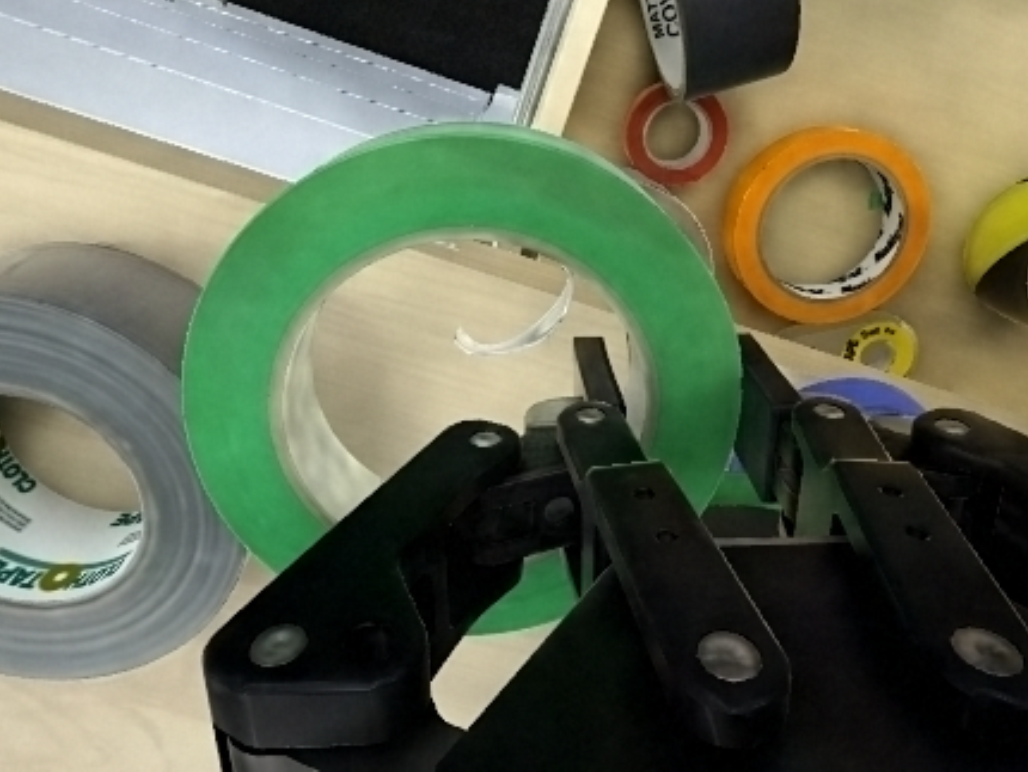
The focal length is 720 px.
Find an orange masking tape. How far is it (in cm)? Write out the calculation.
Location: (809, 146)
Edges: (753, 296), (900, 148)
Span in pixels = √((900 − 753)² + (296 − 148)²) = 209 px
Real span ≈ 10.5 cm
Depth = focal length × real span ÷ span in pixels = 720 × 10.5 ÷ 209 = 36.2 cm
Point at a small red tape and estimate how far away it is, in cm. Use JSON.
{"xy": [689, 173], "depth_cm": 37.4}
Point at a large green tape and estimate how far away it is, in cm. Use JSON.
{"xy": [261, 276], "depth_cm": 14.0}
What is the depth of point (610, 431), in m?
0.118
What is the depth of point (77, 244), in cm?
23.9
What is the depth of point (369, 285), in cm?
25.0
